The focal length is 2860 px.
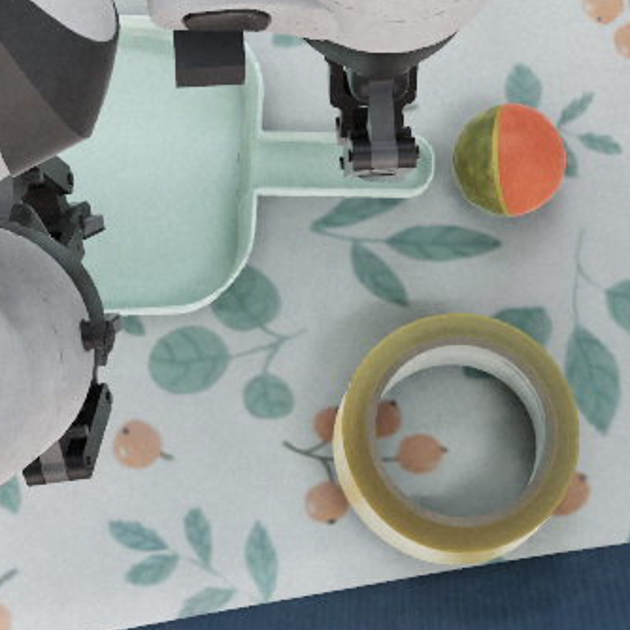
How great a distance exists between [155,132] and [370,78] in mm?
229

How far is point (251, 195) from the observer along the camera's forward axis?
1248mm

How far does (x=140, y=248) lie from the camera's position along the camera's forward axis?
1269 millimetres

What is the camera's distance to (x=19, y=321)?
0.932 m

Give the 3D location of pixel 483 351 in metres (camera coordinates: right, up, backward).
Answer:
(0.072, -0.016, -1.227)

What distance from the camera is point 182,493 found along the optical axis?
4.107 feet

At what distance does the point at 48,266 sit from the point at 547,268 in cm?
35.5

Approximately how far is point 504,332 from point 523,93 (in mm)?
129

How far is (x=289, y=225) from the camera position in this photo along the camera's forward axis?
4.188 feet

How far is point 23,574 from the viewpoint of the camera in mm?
1242

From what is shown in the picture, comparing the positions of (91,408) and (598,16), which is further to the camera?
(598,16)

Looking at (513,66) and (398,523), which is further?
(513,66)

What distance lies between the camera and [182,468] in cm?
125.4

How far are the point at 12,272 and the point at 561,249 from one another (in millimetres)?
394

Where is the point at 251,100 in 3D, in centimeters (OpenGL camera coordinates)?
(-2.8, 9.5, -126.8)

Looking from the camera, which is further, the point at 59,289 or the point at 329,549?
the point at 329,549

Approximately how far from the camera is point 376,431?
4.136 ft
